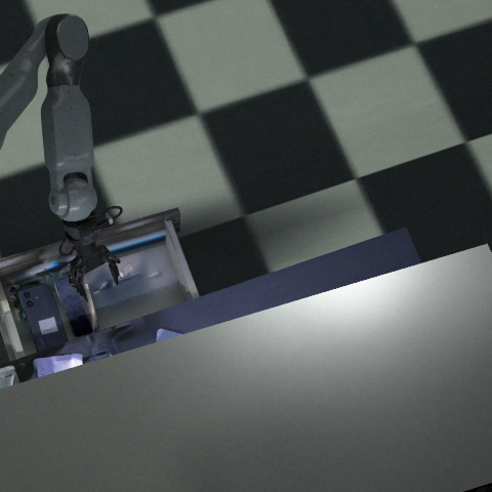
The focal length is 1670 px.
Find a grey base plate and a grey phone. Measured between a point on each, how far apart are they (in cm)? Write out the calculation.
Grey base plate: pixel (10, 377), depth ~ 378.8 cm
Grey phone: pixel (40, 323), depth ~ 397.1 cm
Gap in the image plane ~ 13.0 cm
Depth gap = 397.1 - 378.8 = 18.3 cm
Total distance = sqrt(gap in the image plane**2 + depth gap**2) = sqrt(13.0**2 + 18.3**2) = 22.4 cm
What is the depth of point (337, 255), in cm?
391.3
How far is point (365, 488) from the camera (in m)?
3.220
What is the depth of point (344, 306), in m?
3.378
